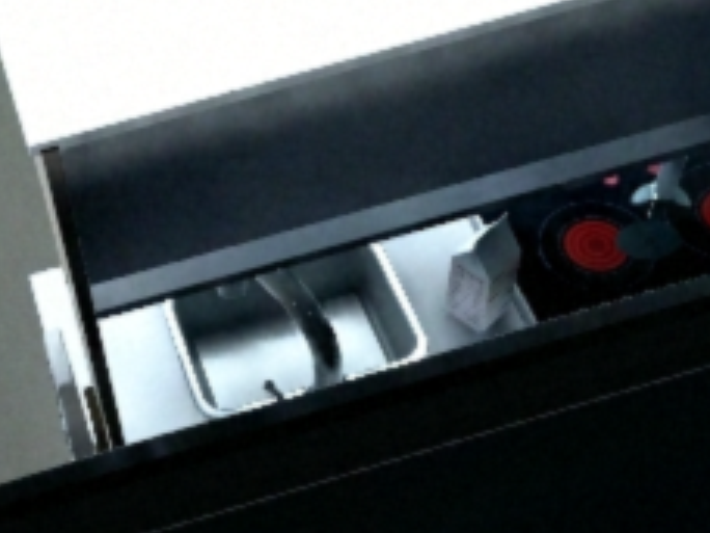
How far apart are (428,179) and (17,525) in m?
0.500

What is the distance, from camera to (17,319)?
1.708 meters

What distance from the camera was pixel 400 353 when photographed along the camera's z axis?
1162mm

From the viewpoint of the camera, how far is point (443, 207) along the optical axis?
788mm

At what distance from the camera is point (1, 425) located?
1.618m

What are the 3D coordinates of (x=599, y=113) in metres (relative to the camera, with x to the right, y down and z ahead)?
(0.132, -0.084, 0.793)

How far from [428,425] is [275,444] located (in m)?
0.036

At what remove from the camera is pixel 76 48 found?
0.671 metres

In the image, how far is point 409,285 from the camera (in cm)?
115.5

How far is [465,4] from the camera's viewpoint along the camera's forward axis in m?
0.690

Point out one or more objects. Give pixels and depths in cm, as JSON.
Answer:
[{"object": "milk carton", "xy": [468, 291], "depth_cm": 109.9}, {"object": "white toy phone", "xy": [73, 419], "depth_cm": 89.1}]

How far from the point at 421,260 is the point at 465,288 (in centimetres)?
8.1

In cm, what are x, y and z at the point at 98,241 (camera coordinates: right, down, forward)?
(-13.6, -1.3, 72.2)

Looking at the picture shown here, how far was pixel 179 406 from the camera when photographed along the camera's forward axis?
1.081 m
